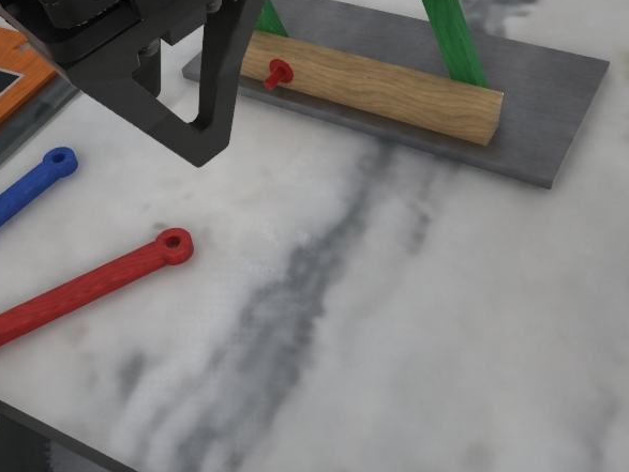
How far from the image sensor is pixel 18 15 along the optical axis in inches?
6.22

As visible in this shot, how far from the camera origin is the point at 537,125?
1.483 feet

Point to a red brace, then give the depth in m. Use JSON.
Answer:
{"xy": [105, 275], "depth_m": 0.394}

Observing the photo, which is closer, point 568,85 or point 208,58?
point 208,58

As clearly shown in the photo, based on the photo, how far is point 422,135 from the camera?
45.3cm

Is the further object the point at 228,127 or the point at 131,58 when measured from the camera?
the point at 228,127

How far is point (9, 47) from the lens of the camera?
0.570 meters

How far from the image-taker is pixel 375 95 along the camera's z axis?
459 mm

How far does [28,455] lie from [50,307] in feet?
0.266

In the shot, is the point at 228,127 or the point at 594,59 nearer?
the point at 228,127

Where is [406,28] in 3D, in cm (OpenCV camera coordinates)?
(7.0, -15.9, 53.4)

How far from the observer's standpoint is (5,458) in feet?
1.107

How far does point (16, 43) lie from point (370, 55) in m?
0.300

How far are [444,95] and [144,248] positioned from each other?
0.675 feet

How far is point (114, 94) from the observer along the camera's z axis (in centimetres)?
17.2

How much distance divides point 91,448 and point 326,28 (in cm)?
35.6

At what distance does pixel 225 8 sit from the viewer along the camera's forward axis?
19.1cm

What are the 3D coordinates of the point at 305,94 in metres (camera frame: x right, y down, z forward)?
(-0.006, -0.100, 0.490)
